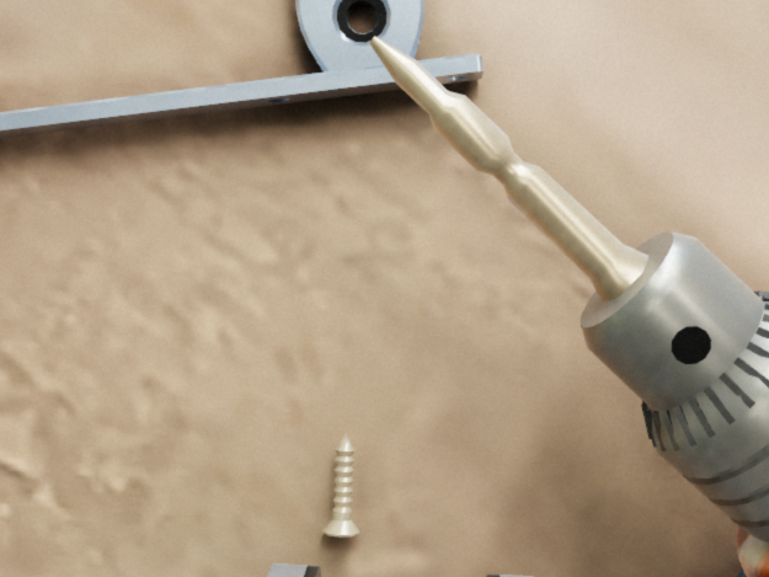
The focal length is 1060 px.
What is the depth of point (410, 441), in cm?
19.8
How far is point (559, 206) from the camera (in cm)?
14.5
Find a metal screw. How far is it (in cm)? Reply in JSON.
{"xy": [345, 463], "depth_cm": 19.5}
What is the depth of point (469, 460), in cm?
19.9
